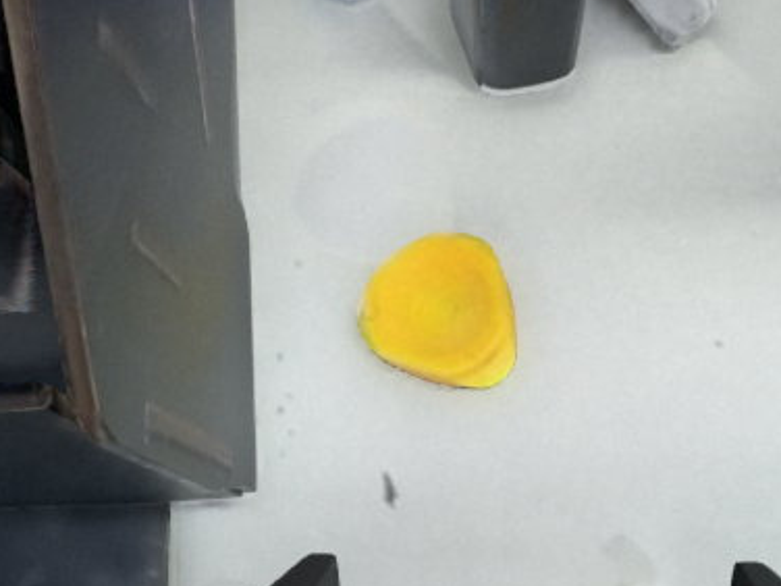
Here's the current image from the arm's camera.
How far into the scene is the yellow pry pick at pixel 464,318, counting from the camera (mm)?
201 millimetres

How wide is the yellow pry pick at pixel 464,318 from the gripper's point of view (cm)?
3.0 centimetres

